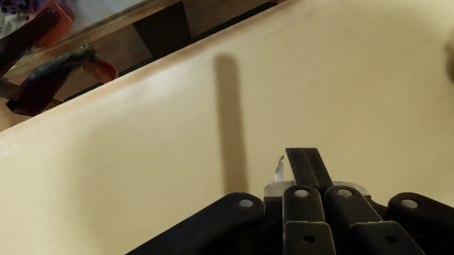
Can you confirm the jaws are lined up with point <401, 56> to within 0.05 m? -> No.
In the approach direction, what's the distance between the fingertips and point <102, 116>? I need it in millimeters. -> Estimated 151 mm.
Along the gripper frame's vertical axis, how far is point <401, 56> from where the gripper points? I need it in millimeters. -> It's 16 mm up in the gripper's frame.
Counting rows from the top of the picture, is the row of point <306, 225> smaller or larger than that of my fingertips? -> The row number is larger for point <306, 225>.
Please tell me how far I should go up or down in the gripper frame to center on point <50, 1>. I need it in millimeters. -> You'd move 57 mm up.
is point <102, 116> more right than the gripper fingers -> No.
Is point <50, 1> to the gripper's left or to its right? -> I'm going with left.
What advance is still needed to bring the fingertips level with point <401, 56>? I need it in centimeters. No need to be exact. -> Approximately 18 cm.
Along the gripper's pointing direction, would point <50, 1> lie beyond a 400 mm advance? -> No.
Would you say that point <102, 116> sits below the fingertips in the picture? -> No.
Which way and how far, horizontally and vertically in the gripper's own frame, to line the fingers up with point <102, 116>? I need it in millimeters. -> The gripper should go 135 mm left and 27 mm down.
